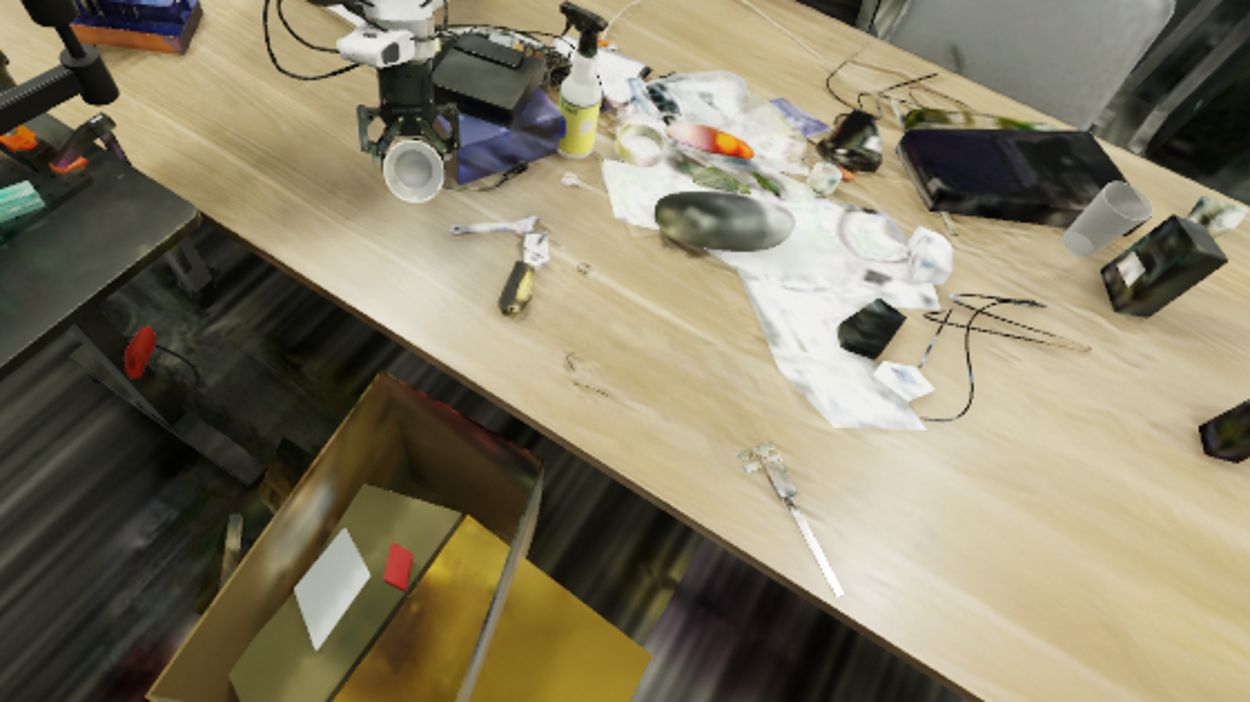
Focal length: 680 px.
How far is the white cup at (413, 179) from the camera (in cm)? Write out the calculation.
Actual size ≈ 9.0 cm
Edge pixels: (413, 140), (413, 202)
Size in pixels = 202 − 140 = 62 px
Depth = focal length × actual size / size in pixels = 680 × 9.0 / 62 = 98.7 cm
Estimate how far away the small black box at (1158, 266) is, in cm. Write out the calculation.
Actual size ≈ 11.4 cm
Edge pixels: (1138, 239), (1179, 296)
Size in pixels = √((1179 − 1138)² + (296 − 239)²) = 70 px
Depth = focal length × actual size / size in pixels = 680 × 11.4 / 70 = 110.7 cm
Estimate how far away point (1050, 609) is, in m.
0.928
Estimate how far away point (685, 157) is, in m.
1.251
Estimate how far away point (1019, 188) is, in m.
1.236
